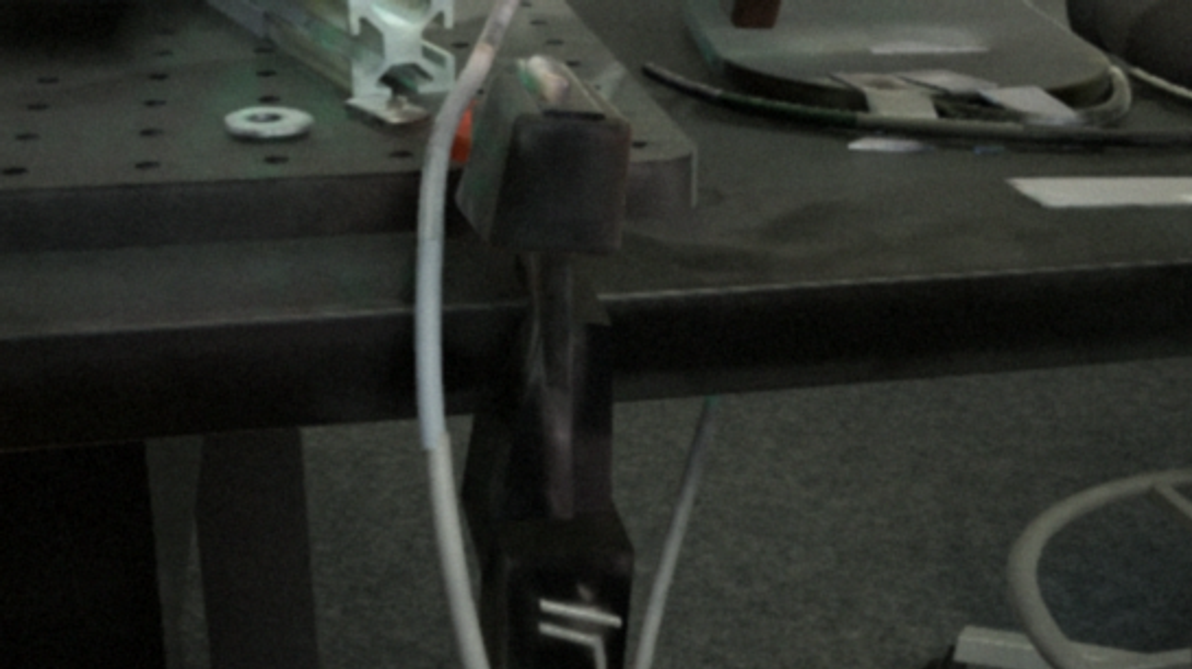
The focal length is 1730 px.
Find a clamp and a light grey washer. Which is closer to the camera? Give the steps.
Clamp: at (532, 508), depth ~ 31.8 cm
Light grey washer: at (289, 116), depth ~ 37.3 cm
Comparison: 31.8 < 37.3
Closer to the camera: clamp
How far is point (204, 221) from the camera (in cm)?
34.2
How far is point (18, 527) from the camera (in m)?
0.41
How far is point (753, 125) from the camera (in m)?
0.44
